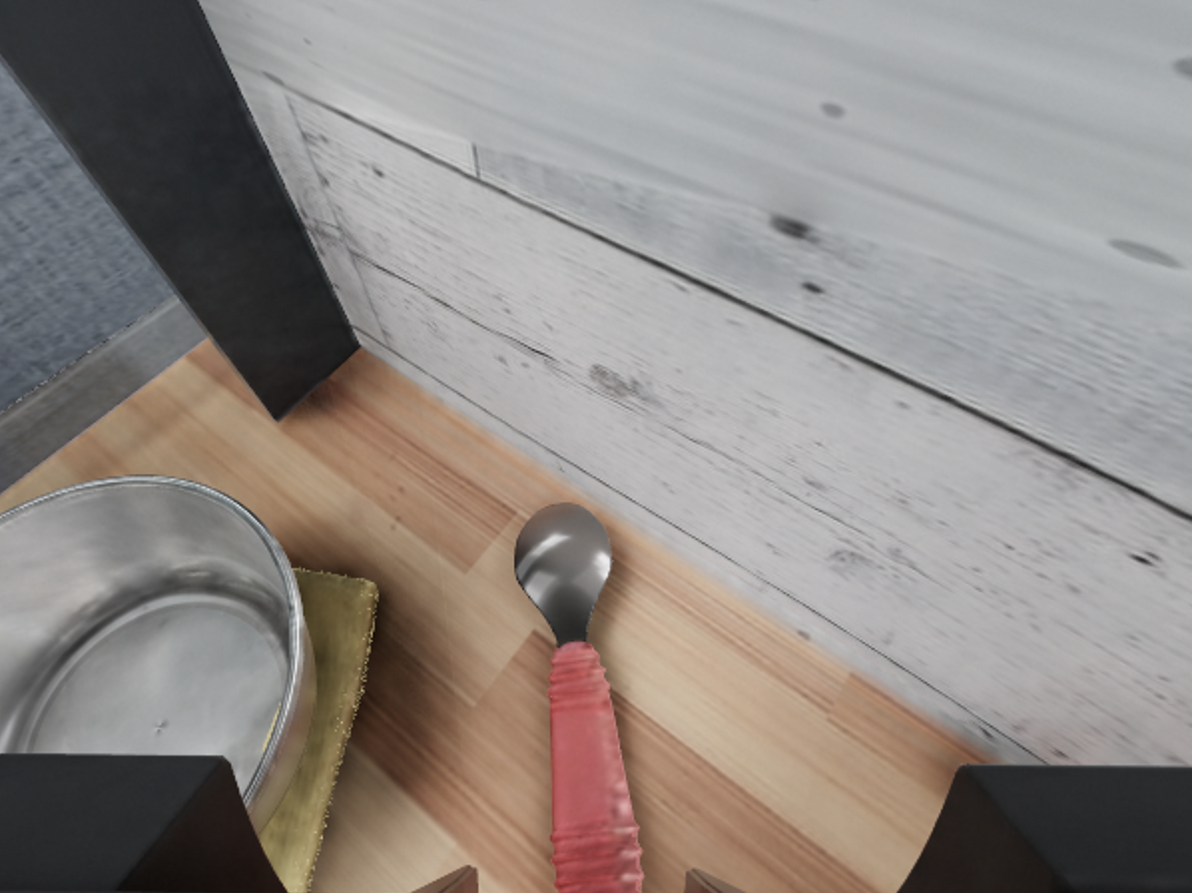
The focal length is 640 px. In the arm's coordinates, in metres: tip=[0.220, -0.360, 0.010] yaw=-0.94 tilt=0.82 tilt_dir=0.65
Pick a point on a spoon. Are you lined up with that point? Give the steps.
Spoon: pixel (563, 559)
Where the gripper would land if it went straight down: (583, 878)
Error right in the image: about -0.007 m
Error up in the image: about 0.086 m
Image right, in the arm's axes = (cos(yaw), sin(yaw)) = (cos(-0.94), sin(-0.94)) = (0.590, -0.808)
Image up, in the arm's axes = (-sin(yaw), cos(yaw)) = (0.808, 0.590)
Move = error right * image right + error up * image up = -0.007 * (0.590, -0.808) + 0.086 * (0.808, 0.590) = (0.065, 0.056) m
New position = tip + move = (0.220, -0.360) + (0.065, 0.056) = (0.285, -0.304) m
Distance to move = sqrt(0.065^2 + 0.056^2) = 0.086 m
Lined up (within 0.02 m)? 0.086 >= 0.02, so no
